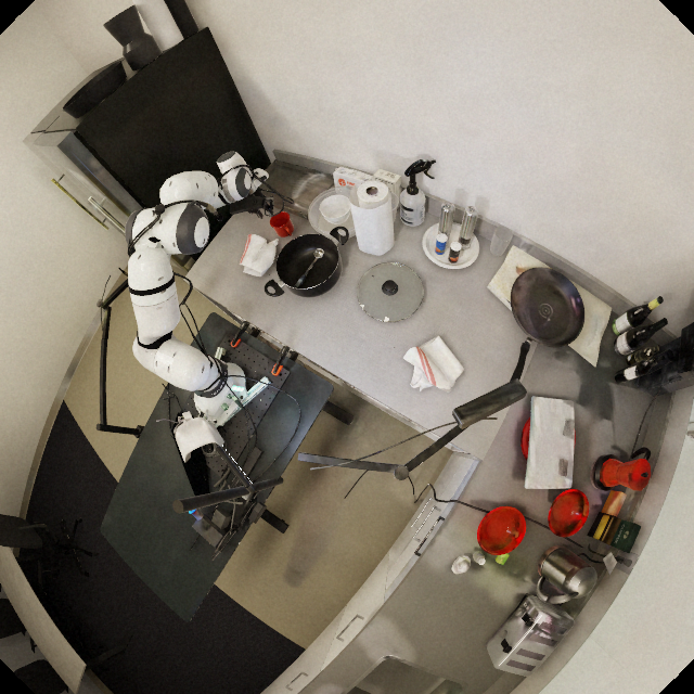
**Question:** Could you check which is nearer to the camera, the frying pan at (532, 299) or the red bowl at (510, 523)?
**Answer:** red bowl

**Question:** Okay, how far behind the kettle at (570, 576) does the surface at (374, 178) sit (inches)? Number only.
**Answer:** 22.0

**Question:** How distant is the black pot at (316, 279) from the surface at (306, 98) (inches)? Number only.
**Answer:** 29.3

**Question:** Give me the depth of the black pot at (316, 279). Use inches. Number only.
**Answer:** 48.6

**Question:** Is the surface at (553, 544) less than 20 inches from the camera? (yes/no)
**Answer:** No

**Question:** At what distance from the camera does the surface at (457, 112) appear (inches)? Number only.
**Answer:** 29.3

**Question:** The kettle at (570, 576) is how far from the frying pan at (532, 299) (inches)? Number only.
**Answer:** 37.8

